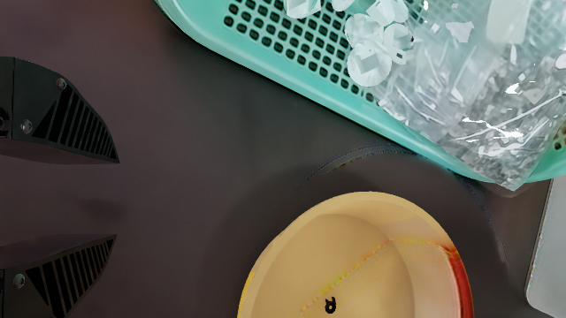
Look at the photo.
Distance of the point at 75,154 from the lens?
Answer:
5.8 in
How far is the white housing seen at 374,68 from where the picture was taken?
Answer:
14.5 in
How far back from the lens is the point at 367,68?
Answer:
14.7 in
I need to know which is nearer the camera, the point at 347,223 or the point at 317,208.
Answer:
the point at 317,208
Please report the distance between the lens and the point at 324,232.
Answer:
14.1 in
How far into the scene is the point at 334,17, counting from the camera?
Answer:
14.6 in
Tell me if the point at 565,142 is beyond 12 in from the camera. Return a boolean.
Answer:
true
